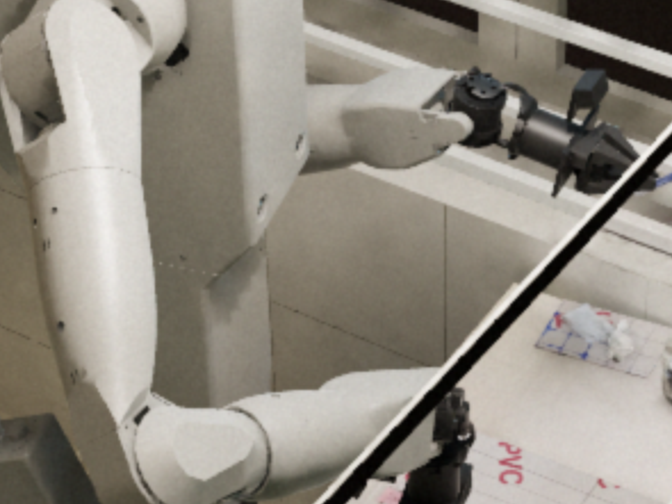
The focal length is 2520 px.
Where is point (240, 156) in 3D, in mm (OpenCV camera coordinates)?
(-102, -102, 2694)

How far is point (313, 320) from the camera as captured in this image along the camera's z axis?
3.624 meters

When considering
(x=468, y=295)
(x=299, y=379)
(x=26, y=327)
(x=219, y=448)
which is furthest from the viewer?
(x=26, y=327)

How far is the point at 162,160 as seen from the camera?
273.6 centimetres

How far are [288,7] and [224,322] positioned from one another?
40.3 centimetres

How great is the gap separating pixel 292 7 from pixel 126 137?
34.7 cm

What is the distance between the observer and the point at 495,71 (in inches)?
134.29

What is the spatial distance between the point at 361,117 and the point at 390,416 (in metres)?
0.434

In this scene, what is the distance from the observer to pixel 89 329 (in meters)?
2.375

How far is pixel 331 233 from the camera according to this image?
349.5cm

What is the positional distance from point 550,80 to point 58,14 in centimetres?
104.5

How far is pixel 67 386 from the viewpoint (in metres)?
2.388

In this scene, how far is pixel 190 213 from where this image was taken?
9.087 ft

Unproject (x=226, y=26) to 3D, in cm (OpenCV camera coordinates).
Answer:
(-11.2, -23.2, 259.2)

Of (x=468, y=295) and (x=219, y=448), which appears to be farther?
(x=468, y=295)

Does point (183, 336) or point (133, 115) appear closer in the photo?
point (133, 115)

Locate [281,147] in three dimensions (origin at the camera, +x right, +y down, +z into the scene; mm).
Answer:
(-61, -116, 2793)

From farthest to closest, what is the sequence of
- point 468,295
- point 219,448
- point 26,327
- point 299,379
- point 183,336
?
point 26,327 → point 299,379 → point 468,295 → point 183,336 → point 219,448

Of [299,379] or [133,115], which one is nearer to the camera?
[133,115]

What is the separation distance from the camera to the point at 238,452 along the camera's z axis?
94.98 inches

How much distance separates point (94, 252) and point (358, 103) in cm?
58.2

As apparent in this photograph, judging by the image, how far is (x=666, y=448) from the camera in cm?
305.2

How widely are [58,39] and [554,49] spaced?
3.374 ft
